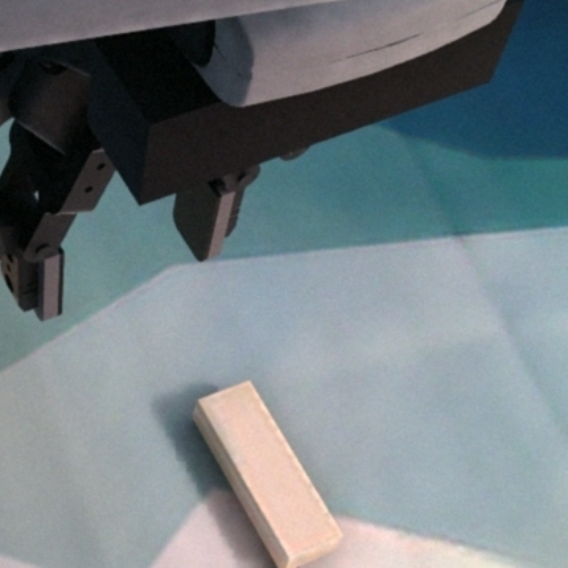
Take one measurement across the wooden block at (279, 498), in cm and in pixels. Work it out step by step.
True span ≈ 7.7 cm
Endpoints: (218, 391), (314, 558)
Apparent span = √((314 − 218)² + (558 − 391)²) = 193 px
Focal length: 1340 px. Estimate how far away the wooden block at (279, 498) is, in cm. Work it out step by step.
Depth = focal length × true span / apparent span = 1340 × 7.7 / 193 = 53.5 cm
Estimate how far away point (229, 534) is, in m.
0.526
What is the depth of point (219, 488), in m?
0.537
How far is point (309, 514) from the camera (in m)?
0.517
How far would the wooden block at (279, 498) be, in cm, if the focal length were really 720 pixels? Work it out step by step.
Depth = focal length × true span / apparent span = 720 × 7.7 / 193 = 28.7 cm
